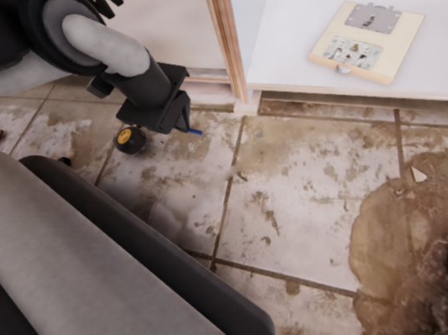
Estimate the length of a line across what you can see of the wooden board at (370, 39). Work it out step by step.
Actual size ≈ 13.6 cm
Edges: (326, 27), (408, 50)
Apparent size = √((408 − 326)² + (50 − 27)²) = 85 px
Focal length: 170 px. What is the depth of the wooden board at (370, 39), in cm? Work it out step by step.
Distance = focal length × actual size ÷ apparent size = 170 × 13.6 ÷ 85 = 27.2 cm
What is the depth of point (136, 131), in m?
0.360
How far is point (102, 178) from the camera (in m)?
0.384
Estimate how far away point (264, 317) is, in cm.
19.3
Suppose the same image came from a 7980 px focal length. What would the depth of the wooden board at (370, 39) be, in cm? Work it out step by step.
Distance = focal length × actual size ÷ apparent size = 7980 × 13.6 ÷ 85 = 1276.8 cm
